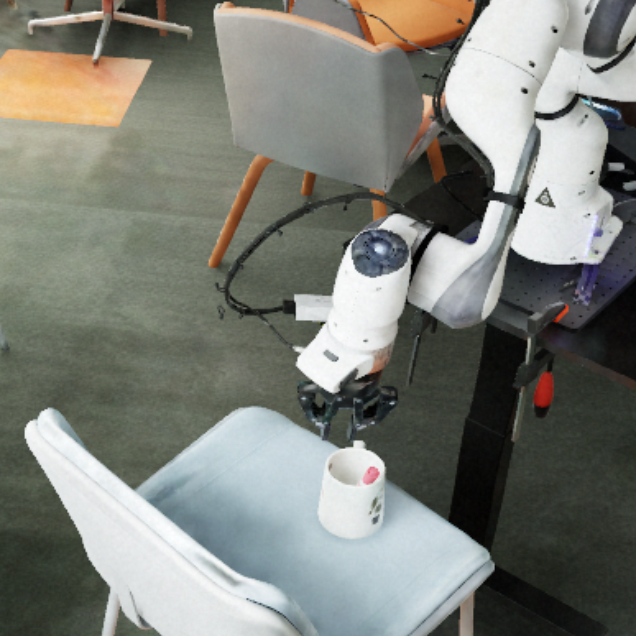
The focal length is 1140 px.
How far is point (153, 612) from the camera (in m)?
1.501
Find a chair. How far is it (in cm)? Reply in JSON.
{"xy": [285, 79], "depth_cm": 283.3}
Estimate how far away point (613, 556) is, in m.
2.470
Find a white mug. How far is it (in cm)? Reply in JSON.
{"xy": [344, 498], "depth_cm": 164.3}
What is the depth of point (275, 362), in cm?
302.0
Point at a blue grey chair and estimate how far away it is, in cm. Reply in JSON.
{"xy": [191, 562], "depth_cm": 126.7}
